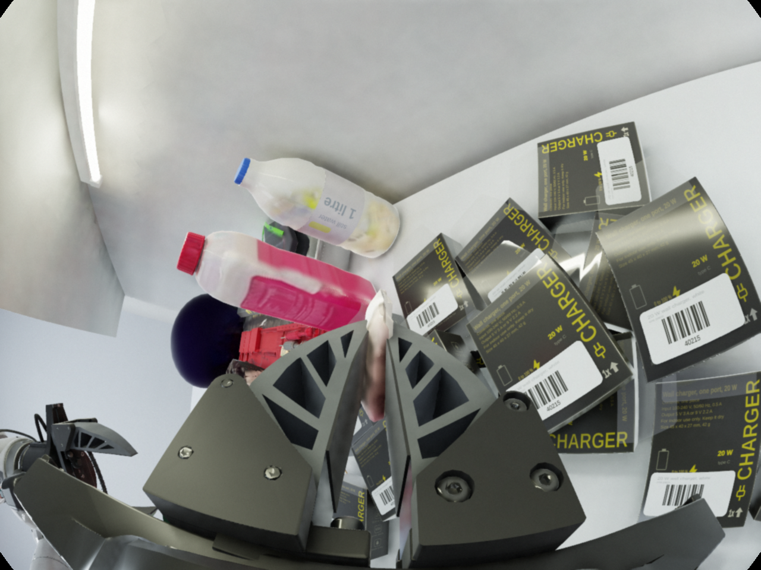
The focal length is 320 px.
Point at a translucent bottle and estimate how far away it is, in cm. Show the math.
Location: (367, 231)
Endpoints: (304, 233), (329, 171)
Size in pixels = √((329 - 304)² + (233 - 171)²) = 67 px
Actual size ≈ 7.7 cm
Distance = focal length × actual size / size in pixels = 320 × 7.7 / 67 = 36.8 cm
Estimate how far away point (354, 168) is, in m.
0.36
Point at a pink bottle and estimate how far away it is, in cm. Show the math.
Location: (340, 295)
Endpoints: (272, 317), (295, 253)
Size in pixels = √((295 - 272)² + (317 - 253)²) = 68 px
Actual size ≈ 7.5 cm
Distance = focal length × actual size / size in pixels = 320 × 7.5 / 68 = 35.3 cm
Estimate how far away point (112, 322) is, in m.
1.03
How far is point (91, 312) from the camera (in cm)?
64.0
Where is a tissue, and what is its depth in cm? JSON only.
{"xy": [374, 379], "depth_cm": 9.7}
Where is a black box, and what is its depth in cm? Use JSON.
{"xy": [654, 243], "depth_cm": 12.5}
